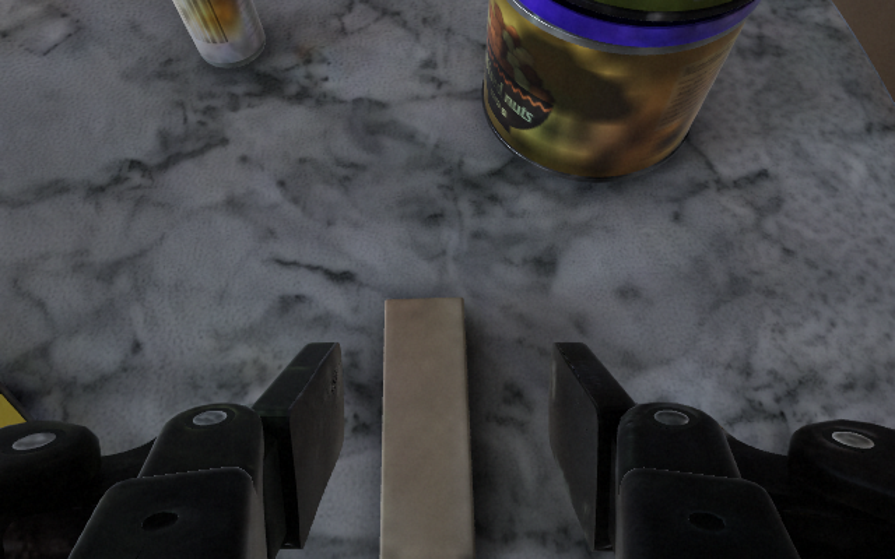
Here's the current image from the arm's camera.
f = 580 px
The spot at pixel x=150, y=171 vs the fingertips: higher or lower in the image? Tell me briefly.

The spot at pixel x=150, y=171 is higher in the image.

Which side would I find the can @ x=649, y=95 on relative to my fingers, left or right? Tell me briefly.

Easy: right.

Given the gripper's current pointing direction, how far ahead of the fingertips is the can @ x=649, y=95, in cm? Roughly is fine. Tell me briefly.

7 cm forward.

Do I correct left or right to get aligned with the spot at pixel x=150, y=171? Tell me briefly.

The answer is left.

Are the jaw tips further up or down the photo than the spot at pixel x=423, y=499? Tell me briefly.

The jaw tips are further up in the photo.

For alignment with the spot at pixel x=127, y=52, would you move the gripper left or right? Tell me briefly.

Confirmed: left.

